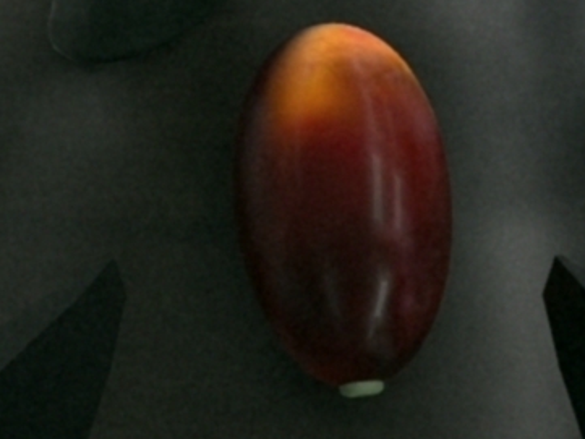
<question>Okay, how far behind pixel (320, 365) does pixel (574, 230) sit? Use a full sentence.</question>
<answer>The distance from the camera to pixel (574, 230) exceeds that to pixel (320, 365) by 4.9 cm.</answer>
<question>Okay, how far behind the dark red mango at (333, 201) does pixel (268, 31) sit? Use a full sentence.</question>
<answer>The distance from the camera to pixel (268, 31) exceeds that to the dark red mango at (333, 201) by 11.0 cm.</answer>
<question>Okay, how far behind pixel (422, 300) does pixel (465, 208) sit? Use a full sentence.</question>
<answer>The distance from the camera to pixel (465, 208) exceeds that to pixel (422, 300) by 6.0 cm.</answer>
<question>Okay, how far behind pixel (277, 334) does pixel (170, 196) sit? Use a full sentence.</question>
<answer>The distance from the camera to pixel (170, 196) exceeds that to pixel (277, 334) by 6.1 cm.</answer>
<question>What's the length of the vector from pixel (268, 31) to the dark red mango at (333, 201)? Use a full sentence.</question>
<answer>The distance separating pixel (268, 31) and the dark red mango at (333, 201) is roughly 14.3 cm.</answer>
